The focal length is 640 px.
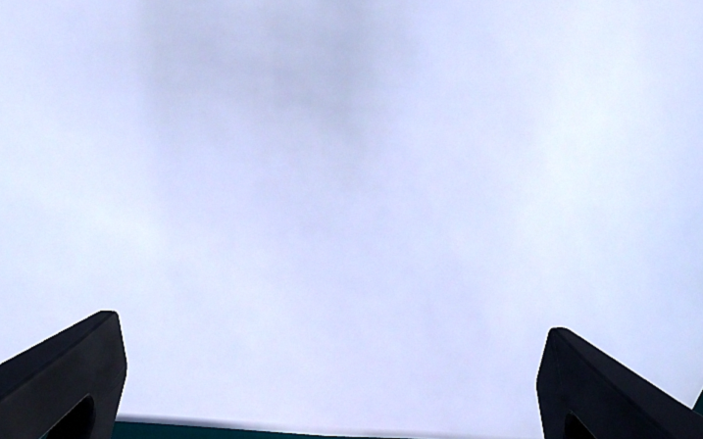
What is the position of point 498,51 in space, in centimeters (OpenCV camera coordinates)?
(5.5, -6.2, 23.8)

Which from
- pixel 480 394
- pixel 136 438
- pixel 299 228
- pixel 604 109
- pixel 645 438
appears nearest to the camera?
pixel 645 438

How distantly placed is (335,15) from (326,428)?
21.9cm

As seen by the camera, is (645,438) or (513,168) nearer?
(645,438)

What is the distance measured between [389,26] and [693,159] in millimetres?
136

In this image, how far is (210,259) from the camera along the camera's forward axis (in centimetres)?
28.8

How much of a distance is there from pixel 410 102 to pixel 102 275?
16.1 centimetres

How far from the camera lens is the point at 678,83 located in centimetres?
24.3

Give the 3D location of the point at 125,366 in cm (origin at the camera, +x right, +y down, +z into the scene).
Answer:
(-4.1, 2.7, 11.5)

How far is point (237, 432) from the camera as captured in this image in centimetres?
35.3

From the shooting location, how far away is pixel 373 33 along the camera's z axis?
235mm

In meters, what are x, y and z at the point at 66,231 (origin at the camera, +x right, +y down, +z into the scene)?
(-0.125, 0.005, 0.281)

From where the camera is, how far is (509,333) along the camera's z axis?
0.309 m

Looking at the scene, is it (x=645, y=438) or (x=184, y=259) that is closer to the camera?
(x=645, y=438)

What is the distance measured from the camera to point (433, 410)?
33.7cm

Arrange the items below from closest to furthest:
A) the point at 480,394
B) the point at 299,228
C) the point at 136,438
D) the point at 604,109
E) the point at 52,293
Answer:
the point at 604,109 → the point at 299,228 → the point at 52,293 → the point at 480,394 → the point at 136,438

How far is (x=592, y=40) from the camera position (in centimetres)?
23.5

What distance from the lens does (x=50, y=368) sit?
86 mm

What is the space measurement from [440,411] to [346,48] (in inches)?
7.82

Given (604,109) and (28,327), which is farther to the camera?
(28,327)

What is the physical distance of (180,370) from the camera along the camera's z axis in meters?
0.324

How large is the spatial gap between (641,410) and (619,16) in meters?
0.190

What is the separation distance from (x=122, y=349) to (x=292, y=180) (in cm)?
16.0
